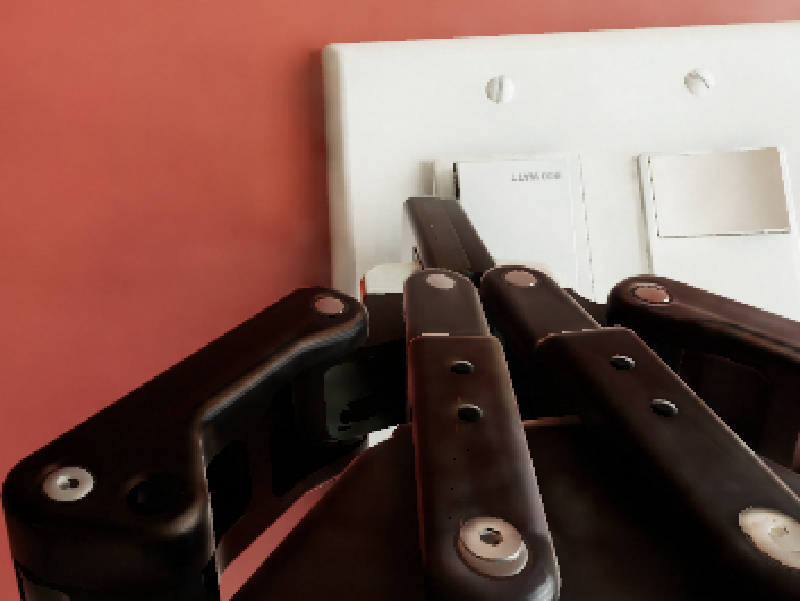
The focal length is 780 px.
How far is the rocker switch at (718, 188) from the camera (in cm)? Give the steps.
Real size ~ 1.8 cm
Edge pixels: (716, 154), (722, 233)
Apparent size = sqrt((722 - 716)**2 + (233 - 154)**2) = 79 px
Depth = focal length * real size / apparent size = 780 * 1.8 / 79 = 17.8 cm
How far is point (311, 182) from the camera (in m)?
0.19
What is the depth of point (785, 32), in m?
0.18
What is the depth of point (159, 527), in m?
0.08
